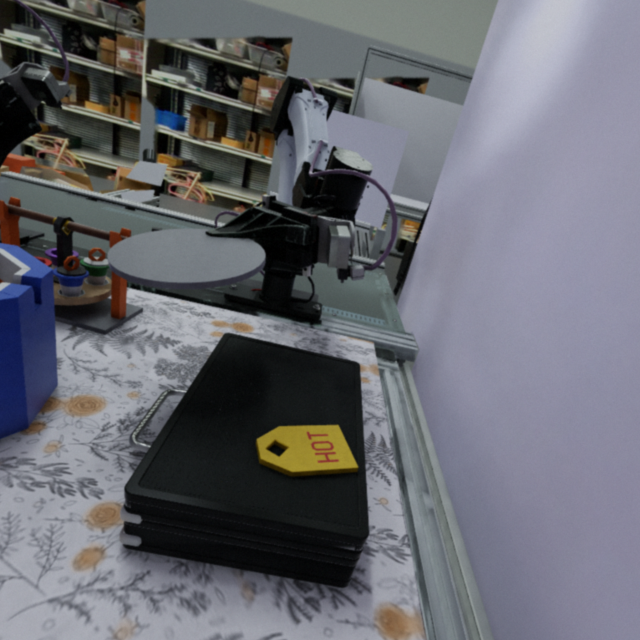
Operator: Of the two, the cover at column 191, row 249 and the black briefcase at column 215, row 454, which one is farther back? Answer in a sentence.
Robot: For the cover at column 191, row 249 versus the black briefcase at column 215, row 454, the deeper object is the cover.
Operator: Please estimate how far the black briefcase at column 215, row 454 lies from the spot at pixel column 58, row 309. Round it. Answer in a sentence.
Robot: distance from the black briefcase at column 215, row 454 to the spot at pixel column 58, row 309 is roughly 44 cm
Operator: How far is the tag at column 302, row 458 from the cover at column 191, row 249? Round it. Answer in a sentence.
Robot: A string stretched from the tag at column 302, row 458 to the cover at column 191, row 249 would measure 25 cm.
